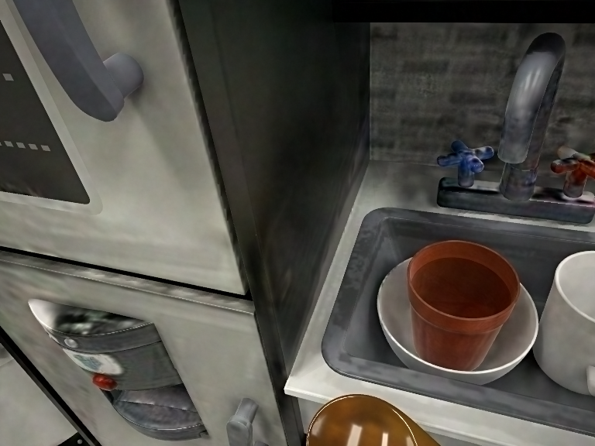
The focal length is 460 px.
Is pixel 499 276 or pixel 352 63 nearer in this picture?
pixel 499 276

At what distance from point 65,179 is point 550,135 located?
0.404 meters

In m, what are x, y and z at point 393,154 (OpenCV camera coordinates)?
(0.102, -0.073, 0.494)

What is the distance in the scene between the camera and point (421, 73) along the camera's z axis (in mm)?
427

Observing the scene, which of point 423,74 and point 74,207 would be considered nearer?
point 74,207

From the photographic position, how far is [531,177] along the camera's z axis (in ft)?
1.258

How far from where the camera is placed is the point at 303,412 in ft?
1.192

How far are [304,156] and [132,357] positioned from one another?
199 mm

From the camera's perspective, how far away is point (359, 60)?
393mm

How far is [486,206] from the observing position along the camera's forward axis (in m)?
0.413

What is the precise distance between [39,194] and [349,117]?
0.772ft

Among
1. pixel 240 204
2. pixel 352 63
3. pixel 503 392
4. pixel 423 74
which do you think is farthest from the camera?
pixel 423 74

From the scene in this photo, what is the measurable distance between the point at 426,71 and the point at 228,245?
0.284m

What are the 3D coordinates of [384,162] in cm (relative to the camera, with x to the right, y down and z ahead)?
(9.4, -6.5, 50.0)

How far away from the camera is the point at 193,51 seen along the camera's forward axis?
0.569ft

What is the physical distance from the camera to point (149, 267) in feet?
0.919

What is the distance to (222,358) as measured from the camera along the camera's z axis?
32.7cm
